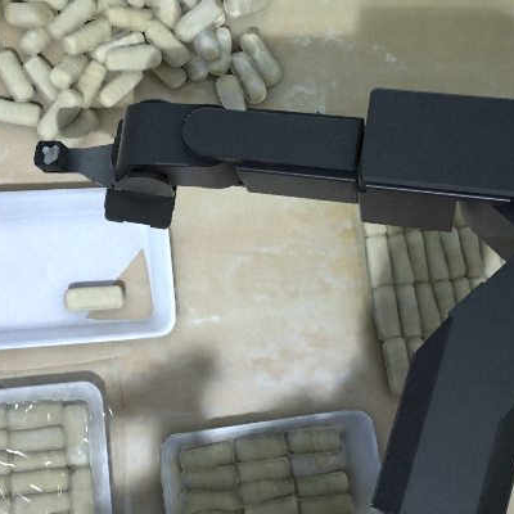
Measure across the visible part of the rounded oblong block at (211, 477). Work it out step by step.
Physical size: about 5.9 cm
Edges: (181, 480), (236, 475)
Apparent size = sqrt((236 - 181)^2 + (480 - 475)^2) = 55 px
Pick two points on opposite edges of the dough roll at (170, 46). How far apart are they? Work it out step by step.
Physical size: about 6.0 cm
Edges: (149, 25), (186, 62)
Apparent size = sqrt((186 - 149)^2 + (62 - 25)^2) = 52 px
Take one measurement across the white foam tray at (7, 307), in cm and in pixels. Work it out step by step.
Physical size: about 17.2 cm
Edges: (56, 188), (64, 344)
Apparent size = sqrt((64 - 56)^2 + (344 - 188)^2) = 156 px
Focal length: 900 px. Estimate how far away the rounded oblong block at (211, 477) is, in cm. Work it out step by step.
Depth = focal length * physical size / apparent size = 900 * 5.9 / 55 = 96.5 cm
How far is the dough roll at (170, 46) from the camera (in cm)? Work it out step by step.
Depth = focal length * physical size / apparent size = 900 * 6.0 / 52 = 103.8 cm
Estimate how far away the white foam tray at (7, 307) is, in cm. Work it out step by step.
Depth = focal length * physical size / apparent size = 900 * 17.2 / 156 = 99.2 cm
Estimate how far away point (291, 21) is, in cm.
112.9
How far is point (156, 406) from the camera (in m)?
1.002
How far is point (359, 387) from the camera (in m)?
1.046
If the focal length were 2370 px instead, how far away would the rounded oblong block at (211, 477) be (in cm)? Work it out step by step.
Depth = focal length * physical size / apparent size = 2370 * 5.9 / 55 = 254.2 cm
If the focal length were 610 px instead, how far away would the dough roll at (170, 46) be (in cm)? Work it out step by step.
Depth = focal length * physical size / apparent size = 610 * 6.0 / 52 = 70.4 cm
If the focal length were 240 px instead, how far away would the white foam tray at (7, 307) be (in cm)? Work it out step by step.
Depth = focal length * physical size / apparent size = 240 * 17.2 / 156 = 26.5 cm
